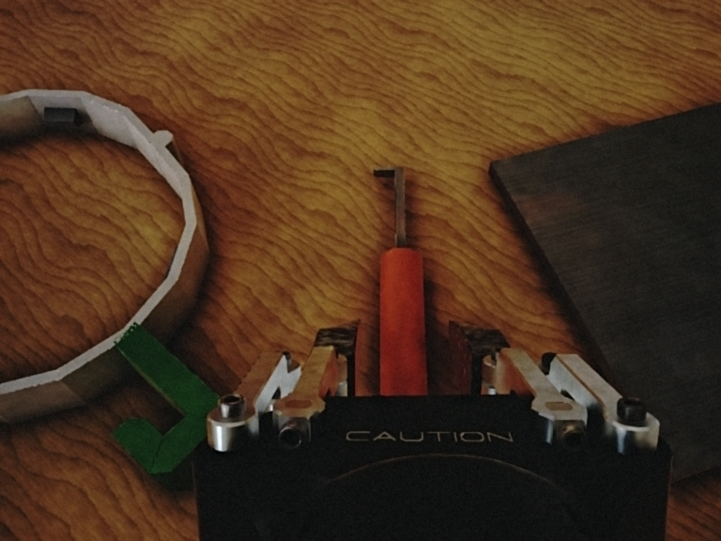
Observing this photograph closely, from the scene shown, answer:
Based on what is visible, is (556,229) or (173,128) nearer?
(556,229)

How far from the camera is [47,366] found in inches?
9.58

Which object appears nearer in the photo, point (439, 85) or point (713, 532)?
point (713, 532)

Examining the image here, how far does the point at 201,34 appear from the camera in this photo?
0.356 meters

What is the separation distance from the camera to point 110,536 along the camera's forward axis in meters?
0.208

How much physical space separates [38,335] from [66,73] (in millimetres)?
165

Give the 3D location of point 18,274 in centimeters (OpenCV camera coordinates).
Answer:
(-14.9, 0.2, 26.8)

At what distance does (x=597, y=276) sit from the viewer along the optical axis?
0.248m

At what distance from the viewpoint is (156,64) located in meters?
0.343

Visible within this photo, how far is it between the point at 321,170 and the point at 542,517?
0.765ft

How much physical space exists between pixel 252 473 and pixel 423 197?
19.4 cm

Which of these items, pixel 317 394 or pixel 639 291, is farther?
pixel 639 291

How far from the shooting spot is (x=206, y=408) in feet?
0.680

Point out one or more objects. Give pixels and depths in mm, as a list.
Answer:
- pick (406, 287): 239 mm
- white open ring (165, 378): 214 mm

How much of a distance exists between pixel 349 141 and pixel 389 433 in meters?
0.206

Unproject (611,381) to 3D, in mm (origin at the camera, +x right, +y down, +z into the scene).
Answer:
(93, 41, 229)

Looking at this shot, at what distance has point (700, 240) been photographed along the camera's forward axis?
0.257 m

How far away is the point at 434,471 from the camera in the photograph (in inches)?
3.46
